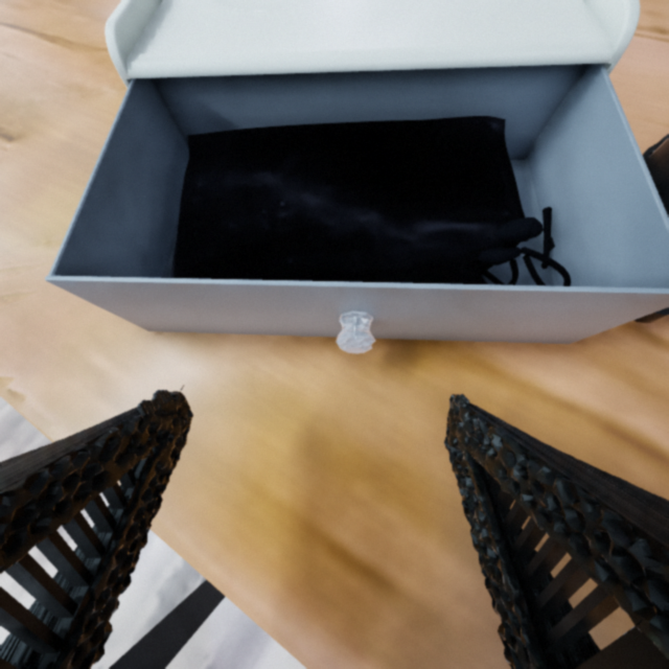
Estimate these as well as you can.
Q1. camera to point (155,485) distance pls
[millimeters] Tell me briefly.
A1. The camera is separated from point (155,485) by 81 millimeters.

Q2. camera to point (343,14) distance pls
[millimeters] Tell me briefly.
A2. The camera is separated from point (343,14) by 148 millimeters.

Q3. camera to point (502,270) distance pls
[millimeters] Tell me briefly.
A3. The camera is separated from point (502,270) by 163 millimeters.

